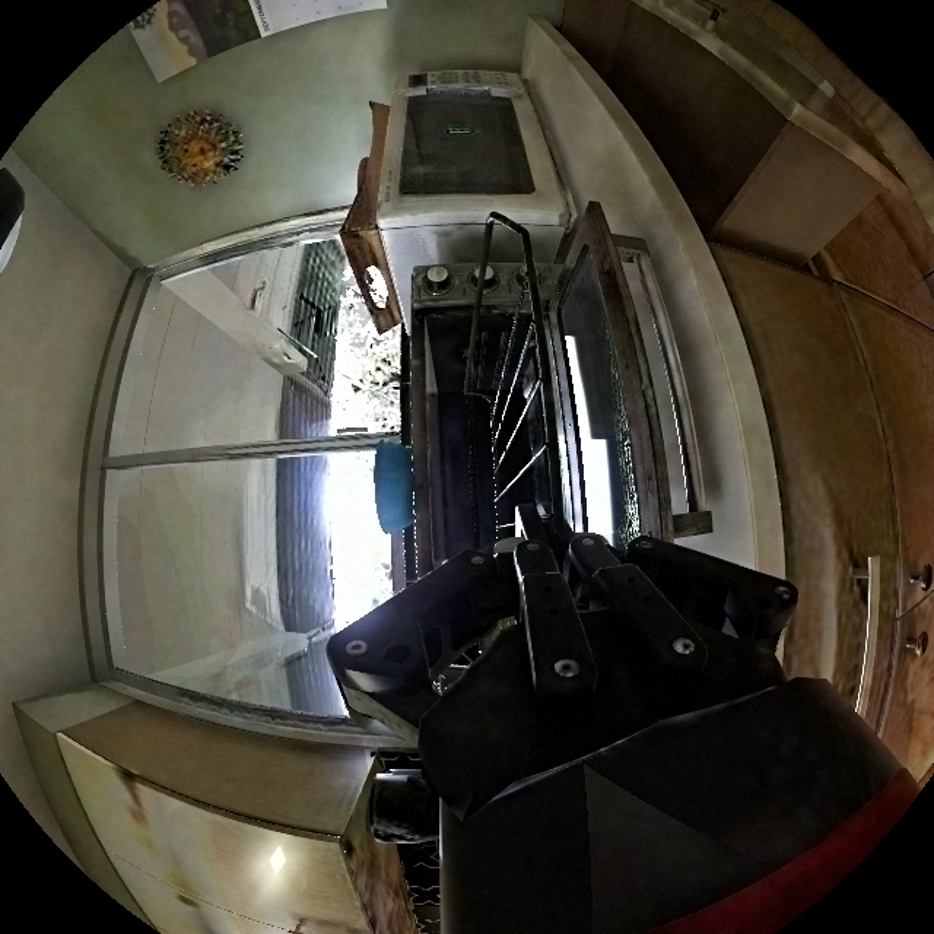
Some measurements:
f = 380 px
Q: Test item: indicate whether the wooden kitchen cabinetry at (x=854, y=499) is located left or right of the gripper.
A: right
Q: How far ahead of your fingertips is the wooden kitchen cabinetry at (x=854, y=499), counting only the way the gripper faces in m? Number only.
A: 0.044
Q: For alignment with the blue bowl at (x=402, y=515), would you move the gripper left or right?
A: left
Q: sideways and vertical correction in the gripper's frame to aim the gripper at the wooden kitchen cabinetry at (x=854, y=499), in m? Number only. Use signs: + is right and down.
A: 0.325, 0.021
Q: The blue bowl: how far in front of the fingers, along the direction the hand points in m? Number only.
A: 0.246
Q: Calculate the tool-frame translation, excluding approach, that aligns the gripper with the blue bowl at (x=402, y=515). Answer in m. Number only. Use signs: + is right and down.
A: -0.096, 0.102
